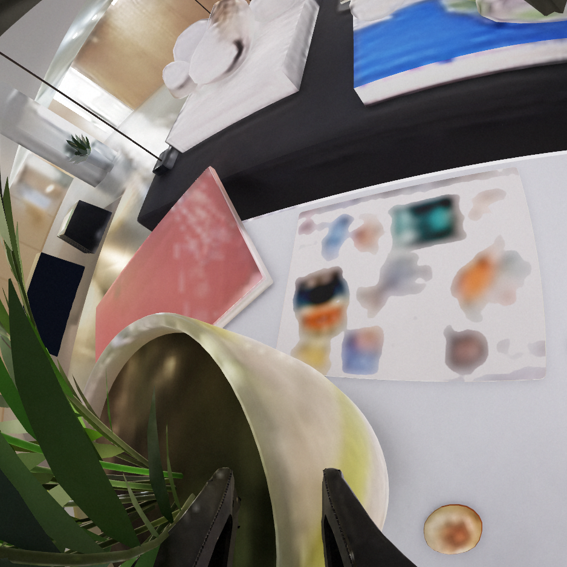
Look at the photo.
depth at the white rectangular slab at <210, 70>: 50.8 centimetres
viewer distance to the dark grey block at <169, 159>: 67.3 centimetres
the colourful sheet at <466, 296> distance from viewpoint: 19.2 centimetres
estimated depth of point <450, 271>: 20.5 centimetres
